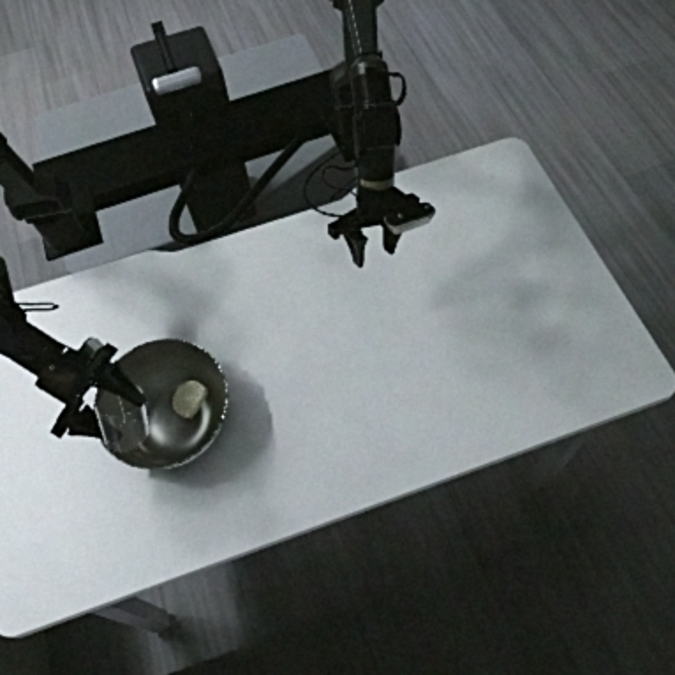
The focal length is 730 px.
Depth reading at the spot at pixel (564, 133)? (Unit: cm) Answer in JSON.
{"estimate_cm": 242}
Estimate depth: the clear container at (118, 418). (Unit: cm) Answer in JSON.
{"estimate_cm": 103}
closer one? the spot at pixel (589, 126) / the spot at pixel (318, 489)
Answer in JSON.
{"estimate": "spot at pixel (318, 489)"}
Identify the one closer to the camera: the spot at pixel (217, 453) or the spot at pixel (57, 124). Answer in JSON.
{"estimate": "spot at pixel (217, 453)"}
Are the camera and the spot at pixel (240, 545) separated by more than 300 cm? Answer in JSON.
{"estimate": false}
